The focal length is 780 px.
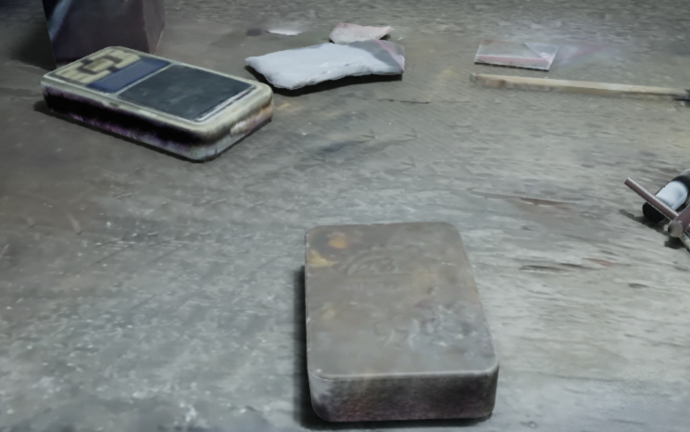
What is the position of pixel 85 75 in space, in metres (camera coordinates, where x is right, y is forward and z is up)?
(-0.143, 0.430, 0.077)

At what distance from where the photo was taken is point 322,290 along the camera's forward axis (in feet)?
0.905

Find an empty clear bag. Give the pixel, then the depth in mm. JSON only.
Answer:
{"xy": [522, 55], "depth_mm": 510}

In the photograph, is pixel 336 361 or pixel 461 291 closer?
pixel 336 361

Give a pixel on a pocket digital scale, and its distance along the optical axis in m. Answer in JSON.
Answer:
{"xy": [191, 118], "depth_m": 0.391}

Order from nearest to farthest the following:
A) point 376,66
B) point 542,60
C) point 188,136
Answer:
point 188,136 → point 376,66 → point 542,60

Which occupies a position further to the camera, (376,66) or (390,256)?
(376,66)

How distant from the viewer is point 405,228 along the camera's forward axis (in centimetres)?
30.9

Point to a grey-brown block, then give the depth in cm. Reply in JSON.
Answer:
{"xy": [372, 348], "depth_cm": 25.2}

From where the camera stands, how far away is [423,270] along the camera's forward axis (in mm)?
286

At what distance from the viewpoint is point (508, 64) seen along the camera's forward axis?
1.632ft

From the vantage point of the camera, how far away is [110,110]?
0.405 meters

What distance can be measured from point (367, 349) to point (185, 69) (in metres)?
0.245

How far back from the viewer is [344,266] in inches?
11.33

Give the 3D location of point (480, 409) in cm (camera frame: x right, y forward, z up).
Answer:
(4.4, 25.1, -6.2)

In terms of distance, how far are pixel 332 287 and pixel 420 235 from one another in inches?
1.89

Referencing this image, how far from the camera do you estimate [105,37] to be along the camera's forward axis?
0.471 m

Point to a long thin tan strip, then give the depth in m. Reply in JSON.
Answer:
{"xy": [673, 95], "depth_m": 0.456}

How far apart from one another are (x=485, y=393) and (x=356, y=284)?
61 mm

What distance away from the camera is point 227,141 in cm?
39.9

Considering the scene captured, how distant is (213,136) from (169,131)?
0.023m
